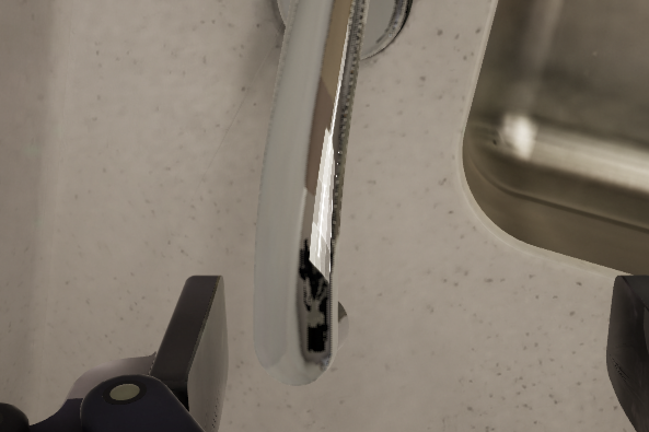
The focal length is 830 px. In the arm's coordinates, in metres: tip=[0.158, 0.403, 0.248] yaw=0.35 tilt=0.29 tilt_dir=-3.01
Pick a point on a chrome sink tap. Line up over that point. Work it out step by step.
Chrome sink tap: pixel (300, 287)
Where the gripper would land: (534, 69)
Gap right in the picture ≈ -0.044 m
Gap up in the picture ≈ -0.023 m
Picture right, in the arm's axes = (cos(yaw), sin(yaw)) = (cos(0.35), sin(0.35)) = (0.939, 0.343)
Picture up, in the arm's axes = (-sin(yaw), cos(yaw)) = (-0.343, 0.939)
Move = gap right × picture right + gap up × picture up = -0.044 × (0.939, 0.343) + (-0.023) × (-0.343, 0.939) = (-0.033, -0.037) m
New position = tip + move = (0.158, 0.403) + (-0.033, -0.037) = (0.125, 0.366) m
Distance to move = √((-0.033)² + (-0.037)²) = 0.050 m
Lined up before moving (within 0.02 m)? 0.050 ≥ 0.02, so no
